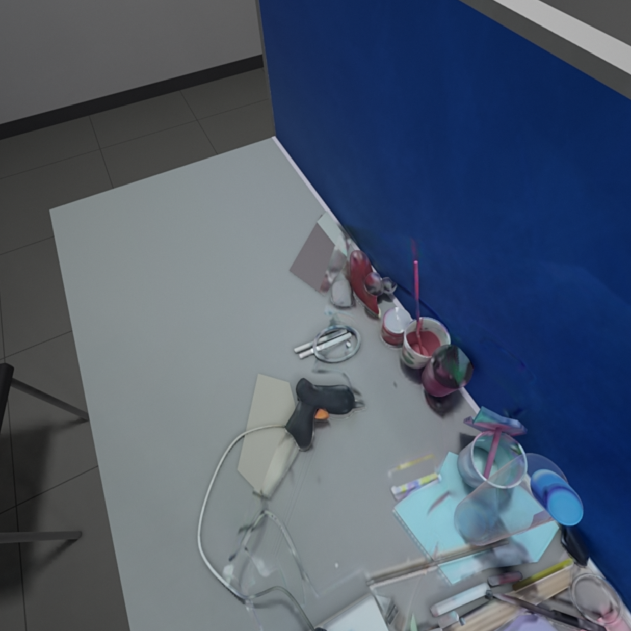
Q: depth of the beige paper seen at (263, 472)
Answer in centimetres.
A: 55.9
Q: Give an estimate of the distance between the brownish grey paper seen at (309, 264) and the black glue gun seen at (306, 406). Answer in centimetres.
A: 30.4
Q: What is the distance between the camera and the light blue paper sheet seen at (430, 511) (centimetres)?
A: 52.7
Q: How far is the surface at (107, 585) from where the picture was taken (centimetres)?
A: 110.3
Q: If you measured from the camera, would the marker seen at (465, 597) or the brownish grey paper seen at (309, 264) be closer?
A: marker
